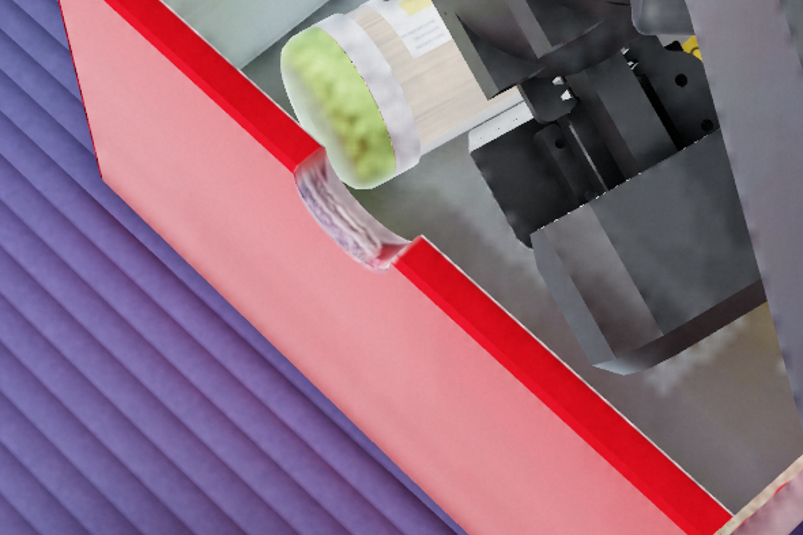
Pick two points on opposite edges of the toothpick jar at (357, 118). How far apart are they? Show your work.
Real size ~ 4.4 cm
Edges: (309, 27), (390, 179)
Size in the image = sqrt((390 - 309)**2 + (179 - 27)**2) = 172 px
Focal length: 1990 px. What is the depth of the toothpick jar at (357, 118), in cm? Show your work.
Depth = focal length * real size / size in the image = 1990 * 4.4 / 172 = 50.9 cm
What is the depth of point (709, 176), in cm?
44.4
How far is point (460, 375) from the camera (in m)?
0.428
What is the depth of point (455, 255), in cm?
53.2
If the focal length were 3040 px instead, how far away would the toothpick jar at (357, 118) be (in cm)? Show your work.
Depth = focal length * real size / size in the image = 3040 * 4.4 / 172 = 77.8 cm
